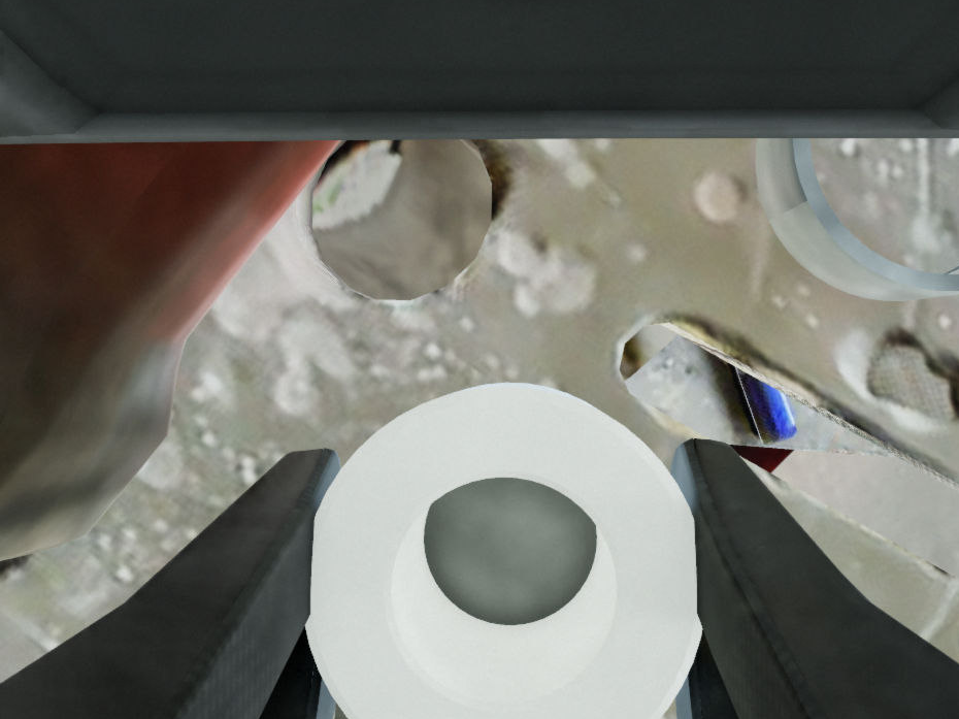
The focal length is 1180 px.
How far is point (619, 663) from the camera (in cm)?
10.0
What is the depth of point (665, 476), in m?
0.100
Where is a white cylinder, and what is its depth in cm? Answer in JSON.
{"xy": [465, 656], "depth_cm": 11.3}
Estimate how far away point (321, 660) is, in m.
0.100
